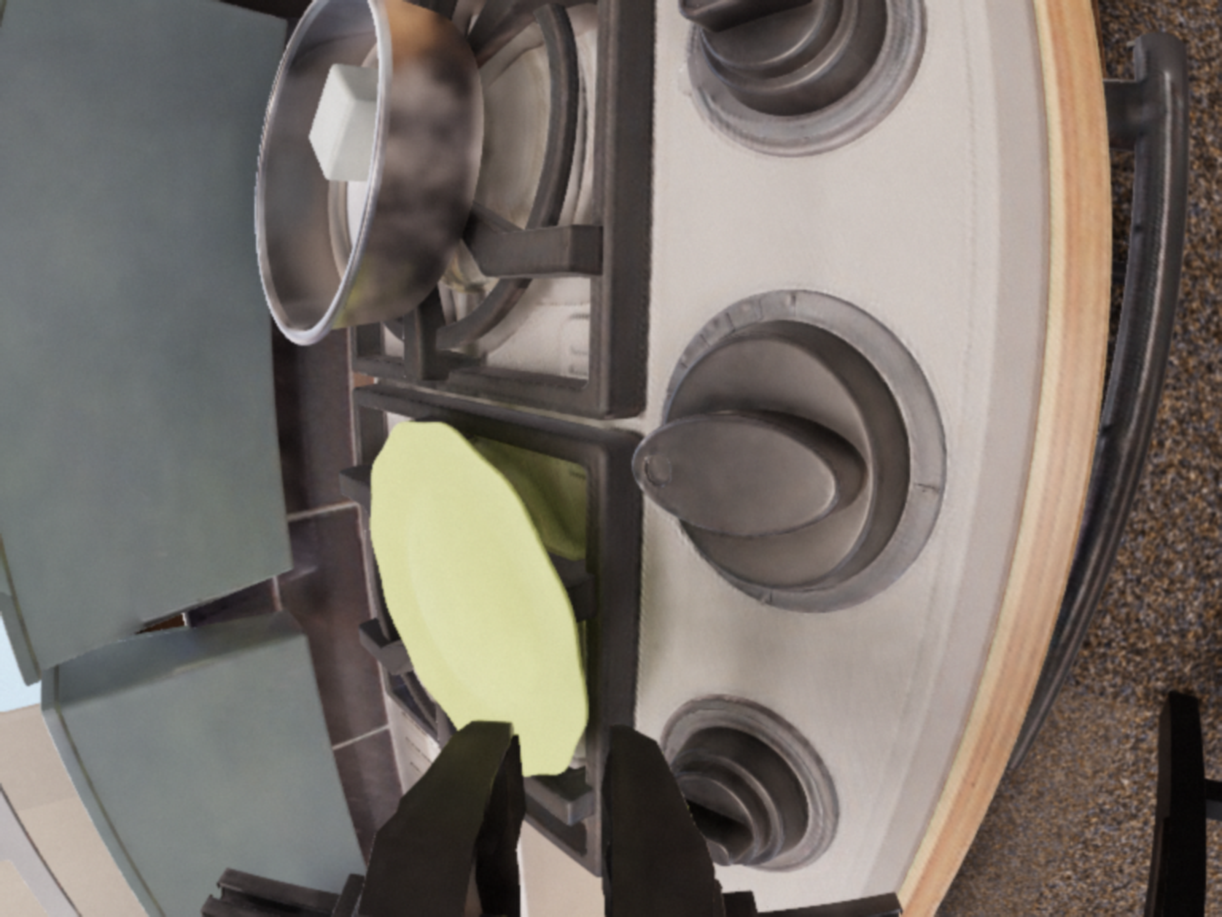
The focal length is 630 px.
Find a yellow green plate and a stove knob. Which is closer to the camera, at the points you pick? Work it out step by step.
Yellow green plate: pixel (436, 494), depth ≈ 15.5 cm
Stove knob: pixel (801, 443), depth ≈ 8.5 cm
Comparison: 8.5 < 15.5
Closer to the camera: stove knob
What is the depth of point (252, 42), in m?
0.175
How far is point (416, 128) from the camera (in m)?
0.111
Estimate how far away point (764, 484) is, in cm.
9.1
